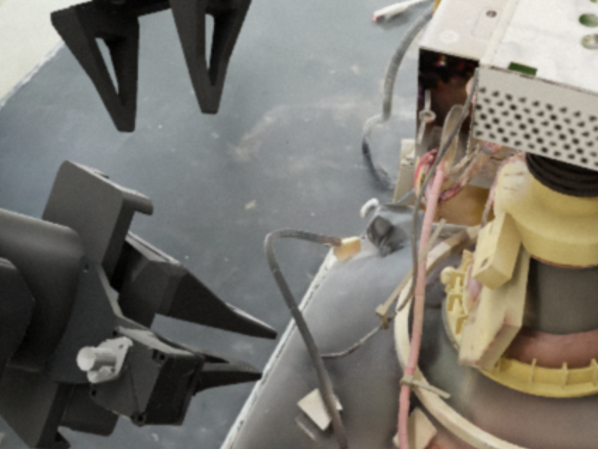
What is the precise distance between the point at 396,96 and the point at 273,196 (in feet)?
0.481

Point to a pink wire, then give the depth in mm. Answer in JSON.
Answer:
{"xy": [418, 300], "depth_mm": 666}

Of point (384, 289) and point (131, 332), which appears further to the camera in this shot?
point (384, 289)

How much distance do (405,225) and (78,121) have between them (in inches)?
14.06

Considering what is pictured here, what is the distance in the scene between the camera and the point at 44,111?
103.4cm

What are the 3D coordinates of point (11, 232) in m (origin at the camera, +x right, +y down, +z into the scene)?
(-0.104, 0.003, 0.496)

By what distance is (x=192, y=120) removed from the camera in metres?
1.036

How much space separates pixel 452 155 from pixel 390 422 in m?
0.138

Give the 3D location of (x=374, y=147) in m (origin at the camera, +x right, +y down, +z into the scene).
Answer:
(0.057, -0.058, 1.027)

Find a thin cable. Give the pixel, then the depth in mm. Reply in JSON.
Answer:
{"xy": [279, 232], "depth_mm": 753}

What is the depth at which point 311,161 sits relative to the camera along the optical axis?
1.013 meters

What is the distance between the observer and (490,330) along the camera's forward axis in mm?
622

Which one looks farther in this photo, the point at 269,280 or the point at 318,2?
the point at 318,2

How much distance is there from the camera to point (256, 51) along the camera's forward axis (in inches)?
43.09

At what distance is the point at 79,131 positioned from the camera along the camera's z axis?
102.2cm

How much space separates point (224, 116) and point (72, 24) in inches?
10.24

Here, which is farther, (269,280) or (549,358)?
(269,280)

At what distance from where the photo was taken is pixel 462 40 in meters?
0.693

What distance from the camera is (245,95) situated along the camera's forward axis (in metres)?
1.059

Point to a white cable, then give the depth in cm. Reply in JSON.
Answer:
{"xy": [397, 6], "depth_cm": 113.3}
